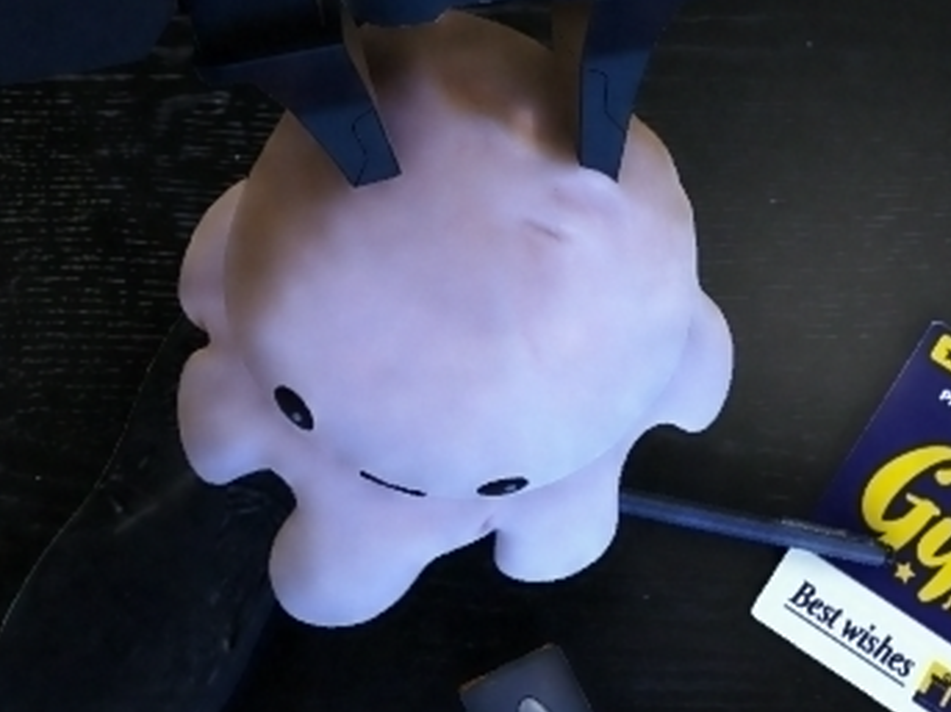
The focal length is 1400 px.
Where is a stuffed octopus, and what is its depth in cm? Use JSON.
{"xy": [445, 358], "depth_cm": 30.1}
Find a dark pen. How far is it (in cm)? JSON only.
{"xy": [650, 502], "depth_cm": 48.9}
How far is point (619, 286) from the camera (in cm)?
31.3
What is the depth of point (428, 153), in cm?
30.1
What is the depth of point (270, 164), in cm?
31.3
